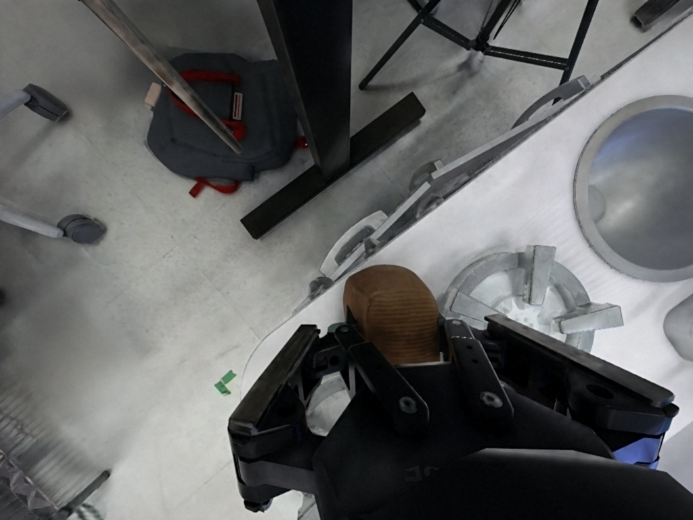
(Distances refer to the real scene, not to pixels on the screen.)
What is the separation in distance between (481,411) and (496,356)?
0.06 m

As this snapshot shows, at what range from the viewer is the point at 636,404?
0.212ft

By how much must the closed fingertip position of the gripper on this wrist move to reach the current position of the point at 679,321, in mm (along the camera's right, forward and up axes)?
(261, 18, -13)

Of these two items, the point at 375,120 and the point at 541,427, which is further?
the point at 375,120

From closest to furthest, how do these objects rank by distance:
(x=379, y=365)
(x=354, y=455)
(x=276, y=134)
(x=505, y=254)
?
(x=354, y=455)
(x=379, y=365)
(x=505, y=254)
(x=276, y=134)

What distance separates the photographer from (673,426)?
0.20 metres

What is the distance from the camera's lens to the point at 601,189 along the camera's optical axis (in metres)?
0.25

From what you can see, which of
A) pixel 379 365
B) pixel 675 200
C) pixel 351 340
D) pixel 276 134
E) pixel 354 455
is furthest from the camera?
pixel 276 134

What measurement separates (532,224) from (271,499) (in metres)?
0.25

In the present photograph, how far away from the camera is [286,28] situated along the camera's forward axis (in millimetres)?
193

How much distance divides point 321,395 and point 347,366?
0.09 m

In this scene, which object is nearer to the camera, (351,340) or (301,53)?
(351,340)

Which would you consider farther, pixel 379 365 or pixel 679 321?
pixel 679 321

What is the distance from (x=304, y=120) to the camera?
34.4 cm

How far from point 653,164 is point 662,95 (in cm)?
7.7

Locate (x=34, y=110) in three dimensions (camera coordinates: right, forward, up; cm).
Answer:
(-82.5, 56.0, 39.6)

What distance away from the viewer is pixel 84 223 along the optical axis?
56.9 centimetres

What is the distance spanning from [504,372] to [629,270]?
0.19 m

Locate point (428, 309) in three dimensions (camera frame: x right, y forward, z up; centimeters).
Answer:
(4.8, 12.4, -2.9)

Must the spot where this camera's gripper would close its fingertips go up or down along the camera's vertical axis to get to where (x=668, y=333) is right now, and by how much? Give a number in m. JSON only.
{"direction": "down", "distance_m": 0.026}

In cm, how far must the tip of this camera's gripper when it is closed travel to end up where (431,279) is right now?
5.6

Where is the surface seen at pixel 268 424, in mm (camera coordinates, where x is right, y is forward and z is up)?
(-24, 65, -50)

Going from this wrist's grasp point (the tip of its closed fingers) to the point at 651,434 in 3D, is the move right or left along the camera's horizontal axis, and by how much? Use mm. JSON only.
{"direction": "right", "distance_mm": 62}

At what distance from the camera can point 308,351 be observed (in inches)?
4.05

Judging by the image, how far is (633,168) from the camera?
235 millimetres

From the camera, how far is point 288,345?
0.10 metres

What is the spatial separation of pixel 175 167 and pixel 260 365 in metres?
0.67
